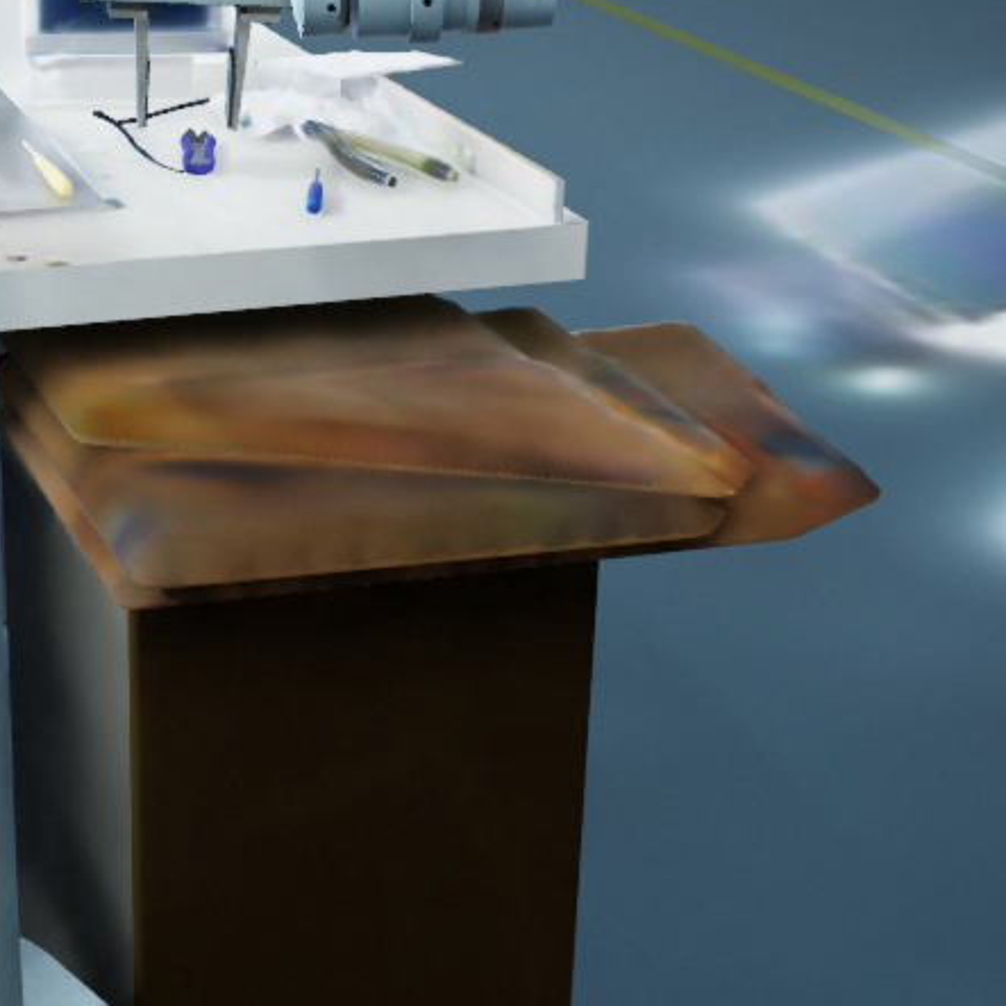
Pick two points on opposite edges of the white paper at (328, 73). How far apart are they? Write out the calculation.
Actual span ~ 16.4 cm
Endpoints: (254, 80), (461, 61)
Apparent span = sqrt((461 - 254)**2 + (80 - 61)**2) = 208 px
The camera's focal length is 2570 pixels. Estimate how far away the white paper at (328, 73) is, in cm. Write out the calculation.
Depth = focal length * actual span / apparent span = 2570 * 16.4 / 208 = 202.6 cm
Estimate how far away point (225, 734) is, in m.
1.633
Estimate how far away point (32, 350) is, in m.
1.721
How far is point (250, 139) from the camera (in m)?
1.923
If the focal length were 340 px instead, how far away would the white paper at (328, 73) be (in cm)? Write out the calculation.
Depth = focal length * actual span / apparent span = 340 * 16.4 / 208 = 26.8 cm
